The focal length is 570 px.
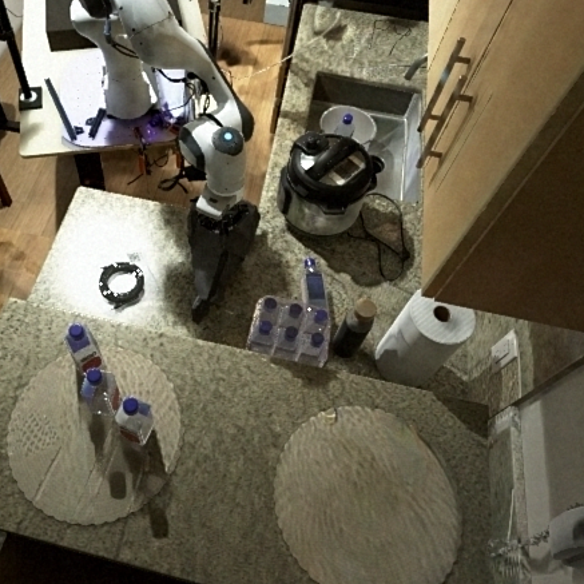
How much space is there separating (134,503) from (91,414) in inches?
8.33

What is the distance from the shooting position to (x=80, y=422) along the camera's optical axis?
1.234 m

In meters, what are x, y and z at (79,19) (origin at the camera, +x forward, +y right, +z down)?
(1.406, -0.569, -0.735)

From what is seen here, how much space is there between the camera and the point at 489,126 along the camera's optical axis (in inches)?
31.49

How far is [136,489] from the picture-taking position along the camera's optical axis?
1.193m

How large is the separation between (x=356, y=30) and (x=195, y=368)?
5.134ft

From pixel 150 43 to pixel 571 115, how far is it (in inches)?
32.35

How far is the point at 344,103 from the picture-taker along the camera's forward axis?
2191 mm

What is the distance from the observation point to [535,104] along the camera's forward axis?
668mm

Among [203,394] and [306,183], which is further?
[306,183]

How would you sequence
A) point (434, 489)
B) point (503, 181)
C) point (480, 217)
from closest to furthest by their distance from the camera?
1. point (503, 181)
2. point (480, 217)
3. point (434, 489)

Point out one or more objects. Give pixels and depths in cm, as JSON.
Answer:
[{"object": "round woven mat", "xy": [382, 471], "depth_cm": 130.0}]

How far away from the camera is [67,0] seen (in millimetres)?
1900

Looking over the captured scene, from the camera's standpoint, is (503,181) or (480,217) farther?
(480,217)

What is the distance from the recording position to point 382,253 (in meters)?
1.720

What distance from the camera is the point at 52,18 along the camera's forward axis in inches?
72.62

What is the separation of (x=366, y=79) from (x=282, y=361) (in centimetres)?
121.1

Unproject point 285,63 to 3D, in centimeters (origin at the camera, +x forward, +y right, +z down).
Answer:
(254.3, -3.3, -105.0)
